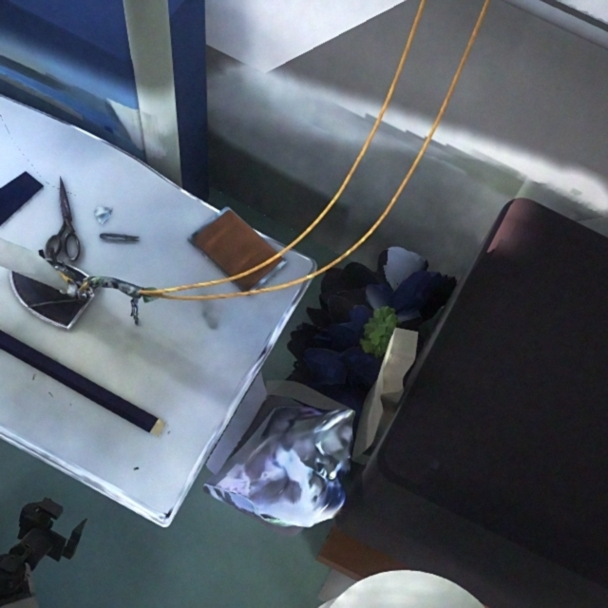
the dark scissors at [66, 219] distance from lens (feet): 7.5
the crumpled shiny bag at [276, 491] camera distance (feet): 7.4
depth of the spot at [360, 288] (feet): 8.8
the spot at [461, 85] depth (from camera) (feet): 7.2
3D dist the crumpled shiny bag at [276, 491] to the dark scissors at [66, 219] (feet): 3.0
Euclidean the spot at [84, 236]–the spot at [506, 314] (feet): 3.7
